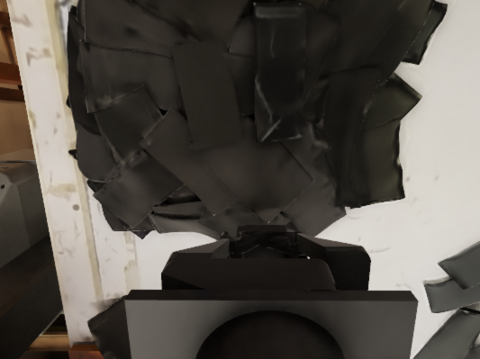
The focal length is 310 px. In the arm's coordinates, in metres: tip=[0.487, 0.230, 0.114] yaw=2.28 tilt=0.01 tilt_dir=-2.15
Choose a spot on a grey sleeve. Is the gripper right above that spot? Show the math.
Grey sleeve: at (474, 258)
Going straight down, the gripper lands at: (261, 195)
Gap right in the picture ≈ 0.251 m
Gap up in the picture ≈ -0.089 m
Picture right, in the arm's axes = (cos(yaw), sin(yaw)) = (cos(2.28), sin(2.28)) = (-0.651, 0.759)
Picture up, in the arm's axes = (-sin(yaw), cos(yaw)) = (-0.759, -0.651)
Move = gap right × picture right + gap up × picture up = 0.251 × (-0.651, 0.759) + (-0.089) × (-0.759, -0.651) = (-0.096, 0.248) m
Goal = tip + move = (0.487, 0.230) + (-0.096, 0.248) = (0.391, 0.478) m
Length of the move = √((-0.096)² + 0.248²) = 0.266 m
Lined up (within 0.02 m)? 0.266 ≥ 0.02, so no
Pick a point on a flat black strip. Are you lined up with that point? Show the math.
Flat black strip: at (212, 87)
Going straight down, the gripper lands at: (261, 195)
Gap right in the picture ≈ -0.043 m
Gap up in the picture ≈ 0.105 m
Picture right, in the arm's axes = (cos(yaw), sin(yaw)) = (cos(2.28), sin(2.28)) = (-0.651, 0.759)
Picture up, in the arm's axes = (-sin(yaw), cos(yaw)) = (-0.759, -0.651)
Move = gap right × picture right + gap up × picture up = -0.043 × (-0.651, 0.759) + 0.105 × (-0.759, -0.651) = (-0.052, -0.101) m
Goal = tip + move = (0.487, 0.230) + (-0.052, -0.101) = (0.435, 0.129) m
Length of the move = √((-0.052)² + (-0.101)²) = 0.114 m
Lined up (within 0.02 m)? 0.114 ≥ 0.02, so no
